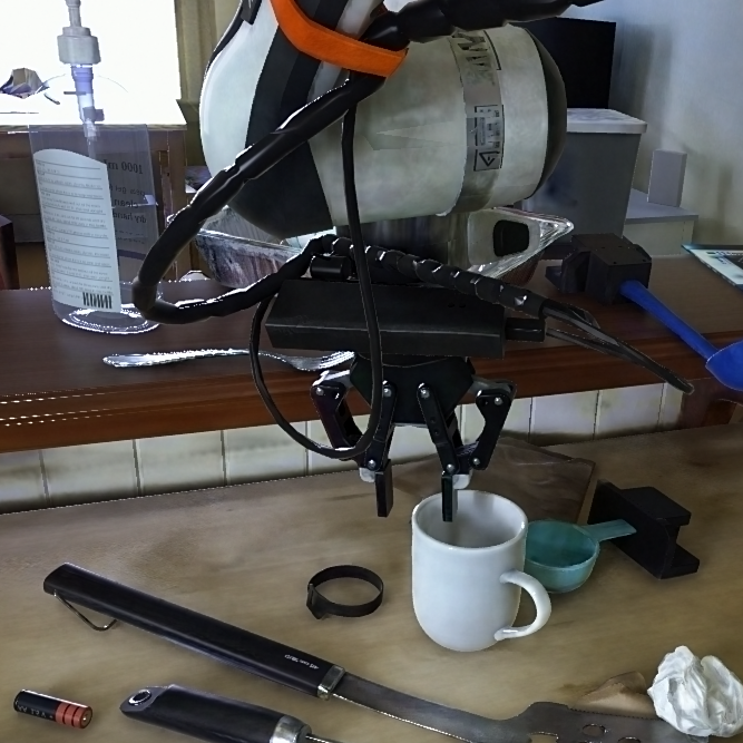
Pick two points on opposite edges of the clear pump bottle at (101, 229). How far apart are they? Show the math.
Physical span ≈ 20.9 cm
Edges: (78, 63), (116, 332)
Apparent span = √((116 - 78)² + (332 - 63)²) = 272 px
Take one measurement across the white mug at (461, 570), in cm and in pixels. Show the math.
Physical span ≈ 8.5 cm
Edges: (412, 584), (525, 553)
Apparent span = √((525 - 412)² + (584 - 553)²) = 117 px
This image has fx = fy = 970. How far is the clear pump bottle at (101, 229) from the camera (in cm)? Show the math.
Depth = focal length × physical span / apparent span = 970 × 20.9 / 272 = 74.5 cm
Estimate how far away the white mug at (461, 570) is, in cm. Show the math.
Depth = focal length × physical span / apparent span = 970 × 8.5 / 117 = 70.5 cm
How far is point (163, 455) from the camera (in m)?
0.937
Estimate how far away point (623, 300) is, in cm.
95.3
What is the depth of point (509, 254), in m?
0.624
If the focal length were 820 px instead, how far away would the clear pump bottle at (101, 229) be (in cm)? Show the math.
Depth = focal length × physical span / apparent span = 820 × 20.9 / 272 = 63.0 cm
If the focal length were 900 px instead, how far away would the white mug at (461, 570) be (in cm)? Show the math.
Depth = focal length × physical span / apparent span = 900 × 8.5 / 117 = 65.4 cm
